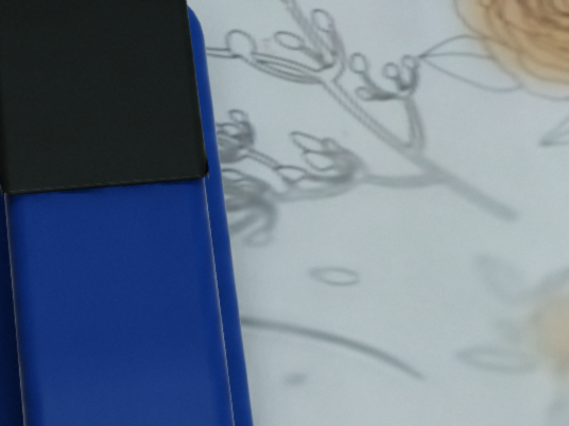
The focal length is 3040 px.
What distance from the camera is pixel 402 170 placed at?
0.456 meters

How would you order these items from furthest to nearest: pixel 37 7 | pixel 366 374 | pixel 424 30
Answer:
pixel 424 30 > pixel 366 374 > pixel 37 7

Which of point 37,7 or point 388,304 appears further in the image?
point 388,304

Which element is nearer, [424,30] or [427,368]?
[427,368]

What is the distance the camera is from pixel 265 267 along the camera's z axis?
0.443m

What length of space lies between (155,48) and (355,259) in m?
0.061

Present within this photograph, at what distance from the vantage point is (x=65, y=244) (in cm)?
38.3

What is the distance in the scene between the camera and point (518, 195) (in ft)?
1.486

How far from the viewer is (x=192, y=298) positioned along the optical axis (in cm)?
38.0

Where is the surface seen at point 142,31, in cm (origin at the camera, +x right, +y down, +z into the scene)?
(-1.9, -2.4, 39.9)

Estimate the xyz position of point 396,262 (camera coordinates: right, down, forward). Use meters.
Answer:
(0.016, 0.007, 0.444)

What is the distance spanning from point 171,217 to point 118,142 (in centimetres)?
1.3

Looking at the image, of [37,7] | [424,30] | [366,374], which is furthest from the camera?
[424,30]

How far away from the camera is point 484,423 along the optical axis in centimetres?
42.6

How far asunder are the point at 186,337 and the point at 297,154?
0.085 meters

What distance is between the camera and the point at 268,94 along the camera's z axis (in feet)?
1.526

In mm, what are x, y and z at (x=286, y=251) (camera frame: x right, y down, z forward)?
(0, 6, 445)

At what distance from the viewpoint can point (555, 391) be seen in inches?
16.92

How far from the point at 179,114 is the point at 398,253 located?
0.210 ft

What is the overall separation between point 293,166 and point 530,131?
0.037 m

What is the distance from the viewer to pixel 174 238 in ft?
1.260

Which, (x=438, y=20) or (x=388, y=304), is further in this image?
(x=438, y=20)

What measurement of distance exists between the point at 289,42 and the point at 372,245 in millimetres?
42
